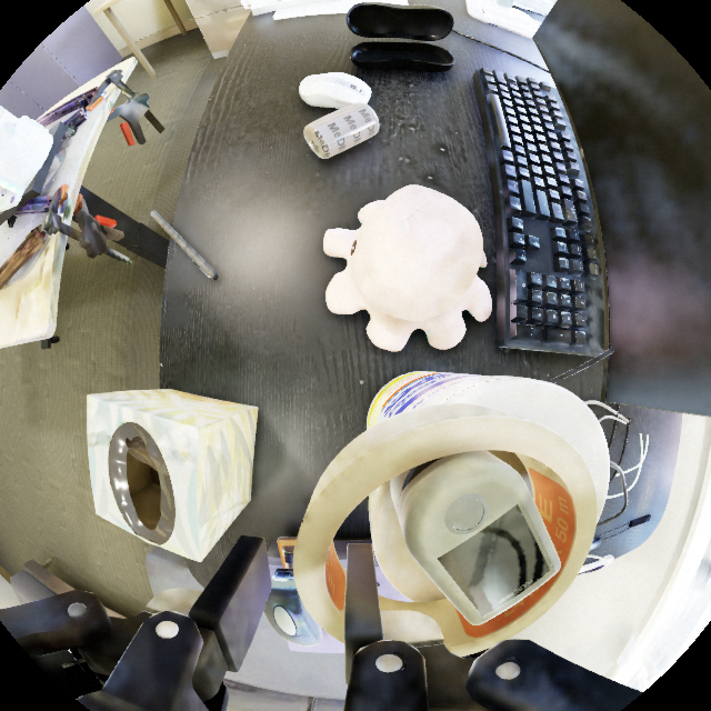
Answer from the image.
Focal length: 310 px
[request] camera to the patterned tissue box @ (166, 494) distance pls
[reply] It's about 17.9cm away.
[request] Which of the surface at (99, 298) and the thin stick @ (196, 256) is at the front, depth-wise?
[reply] The nearer one is the thin stick @ (196, 256).
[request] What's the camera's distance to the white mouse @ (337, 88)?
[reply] That's 28.9cm.
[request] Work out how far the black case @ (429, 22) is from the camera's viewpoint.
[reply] 26.5cm, roughly.
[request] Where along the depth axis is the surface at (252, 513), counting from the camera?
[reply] It's 30.2cm away.
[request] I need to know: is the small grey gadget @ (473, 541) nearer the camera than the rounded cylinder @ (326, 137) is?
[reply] yes
